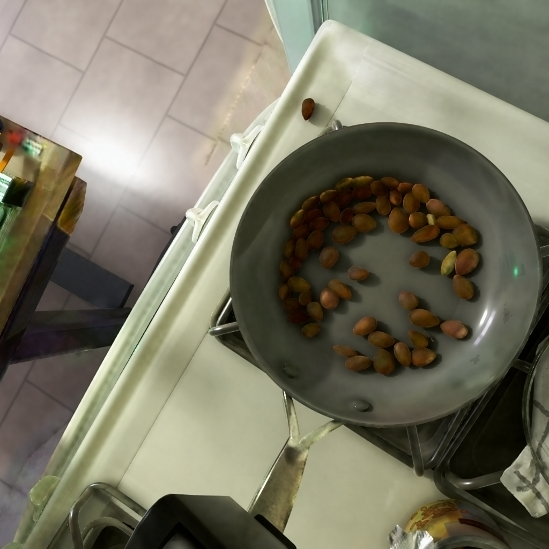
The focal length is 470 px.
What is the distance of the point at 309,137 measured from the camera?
0.410m

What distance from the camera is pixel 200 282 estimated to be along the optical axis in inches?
16.46

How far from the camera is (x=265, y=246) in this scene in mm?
360

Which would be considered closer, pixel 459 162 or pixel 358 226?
pixel 459 162

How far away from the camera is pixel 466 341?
33.9cm

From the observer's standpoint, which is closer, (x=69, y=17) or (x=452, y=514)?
(x=452, y=514)

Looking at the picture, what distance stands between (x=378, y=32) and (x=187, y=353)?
35.5 cm

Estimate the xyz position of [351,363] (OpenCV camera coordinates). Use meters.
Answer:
(0.057, 0.066, 0.348)

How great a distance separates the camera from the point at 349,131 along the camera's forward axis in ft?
1.066

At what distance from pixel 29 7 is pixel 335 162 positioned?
1.611 metres

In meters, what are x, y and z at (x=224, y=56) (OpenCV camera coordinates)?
(-0.147, -0.646, 1.383)

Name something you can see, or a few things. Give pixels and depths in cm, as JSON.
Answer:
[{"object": "almond", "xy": [466, 293], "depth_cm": 33.9}, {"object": "grate", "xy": [71, 521], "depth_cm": 38.8}, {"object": "white checked towel", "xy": [528, 490], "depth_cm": 32.2}]

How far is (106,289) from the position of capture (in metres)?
1.271

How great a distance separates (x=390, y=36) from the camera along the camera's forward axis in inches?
17.59

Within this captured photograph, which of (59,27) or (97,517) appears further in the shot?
(59,27)

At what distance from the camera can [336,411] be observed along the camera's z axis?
1.060ft

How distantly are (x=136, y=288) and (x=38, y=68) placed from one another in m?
0.777

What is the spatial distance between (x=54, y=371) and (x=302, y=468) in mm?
1322
